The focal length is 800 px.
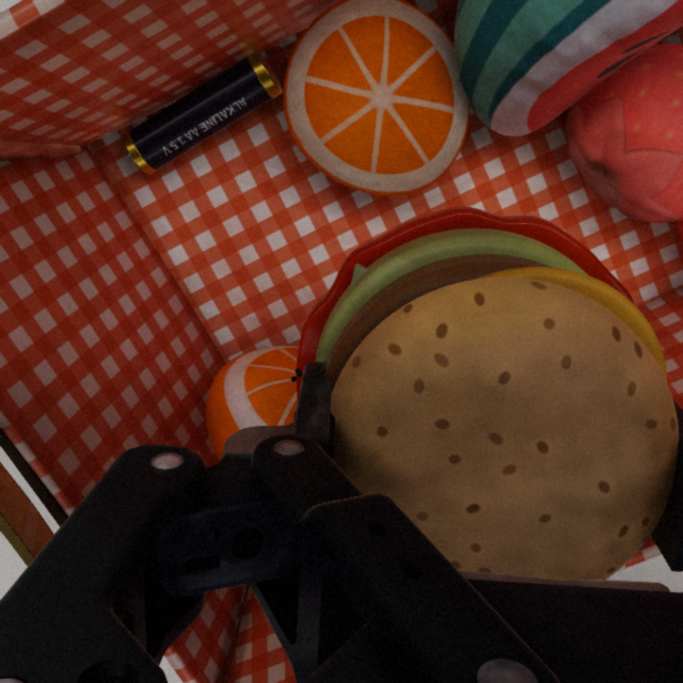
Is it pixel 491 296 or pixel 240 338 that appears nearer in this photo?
pixel 491 296

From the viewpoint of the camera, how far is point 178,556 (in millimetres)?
120

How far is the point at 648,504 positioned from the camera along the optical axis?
0.141 m

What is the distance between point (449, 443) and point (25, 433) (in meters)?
0.112

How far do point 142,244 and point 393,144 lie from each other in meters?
0.093

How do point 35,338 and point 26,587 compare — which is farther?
point 35,338

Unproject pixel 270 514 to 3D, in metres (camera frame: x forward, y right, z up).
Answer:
(0.124, -0.011, -0.027)

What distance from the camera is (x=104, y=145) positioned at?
0.254m

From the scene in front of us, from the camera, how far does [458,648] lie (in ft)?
0.268

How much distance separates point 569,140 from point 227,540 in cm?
16.2

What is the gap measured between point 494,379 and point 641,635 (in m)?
0.048

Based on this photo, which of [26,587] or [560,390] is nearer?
[26,587]

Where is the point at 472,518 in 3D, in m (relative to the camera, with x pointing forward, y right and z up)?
(0.137, 0.023, -0.030)

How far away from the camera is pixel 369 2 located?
0.215 m

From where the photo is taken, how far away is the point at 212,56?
218 millimetres

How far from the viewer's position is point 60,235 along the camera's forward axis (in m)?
0.227

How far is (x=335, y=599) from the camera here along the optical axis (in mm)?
105
